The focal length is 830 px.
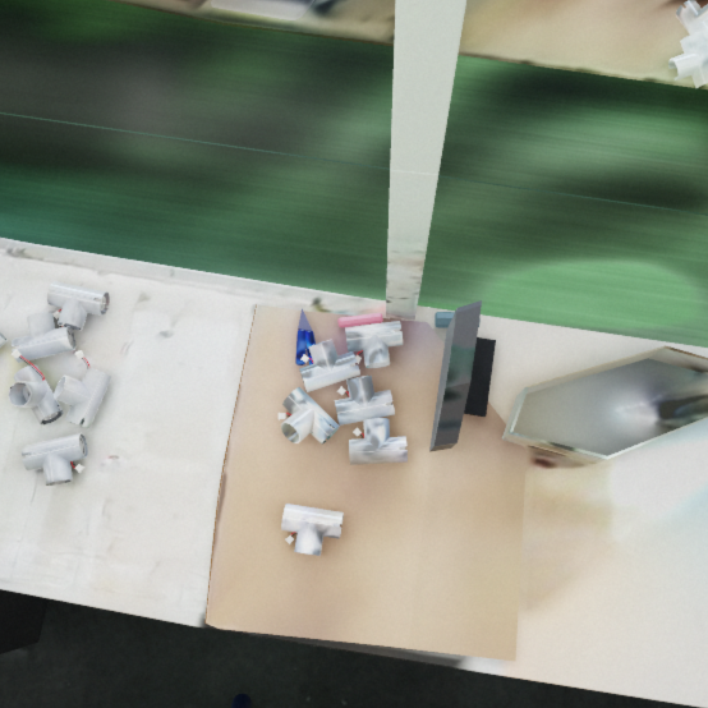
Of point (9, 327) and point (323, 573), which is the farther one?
point (9, 327)

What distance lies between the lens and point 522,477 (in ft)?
3.508

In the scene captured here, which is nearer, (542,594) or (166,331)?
(542,594)

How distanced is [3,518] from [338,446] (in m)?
0.435

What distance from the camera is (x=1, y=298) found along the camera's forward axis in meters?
1.134

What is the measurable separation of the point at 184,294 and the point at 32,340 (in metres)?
0.203

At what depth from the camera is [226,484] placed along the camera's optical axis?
1073 millimetres

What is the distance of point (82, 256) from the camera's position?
3.759ft

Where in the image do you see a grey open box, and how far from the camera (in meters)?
(594, 403), 1.086 meters

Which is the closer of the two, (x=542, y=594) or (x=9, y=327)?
(x=542, y=594)

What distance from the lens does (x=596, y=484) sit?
3.506ft

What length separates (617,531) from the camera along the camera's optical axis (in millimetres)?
1056

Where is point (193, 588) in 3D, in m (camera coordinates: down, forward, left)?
(0.292, 1.049, 0.200)

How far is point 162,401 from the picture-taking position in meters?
1.100

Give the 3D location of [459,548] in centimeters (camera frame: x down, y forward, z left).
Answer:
(24.4, 105.1, -13.3)

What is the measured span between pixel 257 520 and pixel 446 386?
0.314 m

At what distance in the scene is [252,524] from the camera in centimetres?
106.2

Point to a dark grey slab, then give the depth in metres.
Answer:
[460, 363], 0.936 metres

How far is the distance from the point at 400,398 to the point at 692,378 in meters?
0.386
